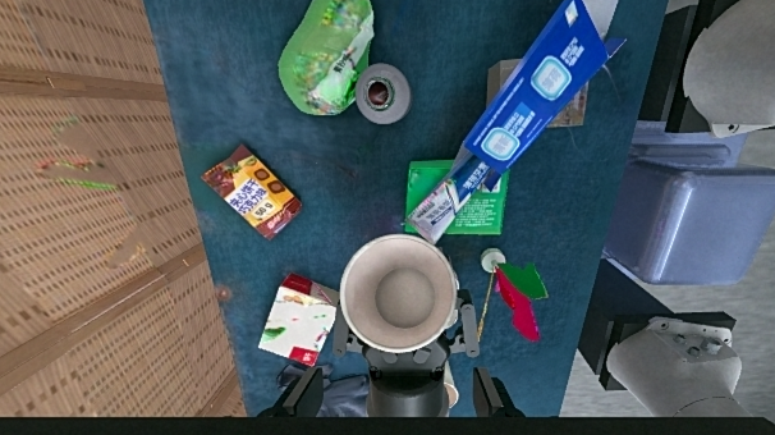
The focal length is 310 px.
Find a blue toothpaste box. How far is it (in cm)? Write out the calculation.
Location: (572, 24)
Endpoints: (519, 63), (565, 104)
Size in the image = √((565 - 519)² + (104 - 63)²) = 62 px
True size ≈ 6.8 cm
Distance = focal length × true size / size in the image = 310 × 6.8 / 62 = 34.0 cm
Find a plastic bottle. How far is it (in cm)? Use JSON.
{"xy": [372, 91], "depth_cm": 39.7}
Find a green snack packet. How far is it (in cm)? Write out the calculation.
Location: (340, 13)
Endpoints: (293, 34), (368, 62)
Size in the image = √((368 - 293)² + (62 - 34)²) = 80 px
True size ≈ 9.8 cm
Distance = focal length × true size / size in the image = 310 × 9.8 / 80 = 38.0 cm
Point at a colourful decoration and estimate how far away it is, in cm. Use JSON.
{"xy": [512, 280], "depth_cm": 44.7}
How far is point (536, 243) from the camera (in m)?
0.530
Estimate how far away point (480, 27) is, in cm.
40.6
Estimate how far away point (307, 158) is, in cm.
47.4
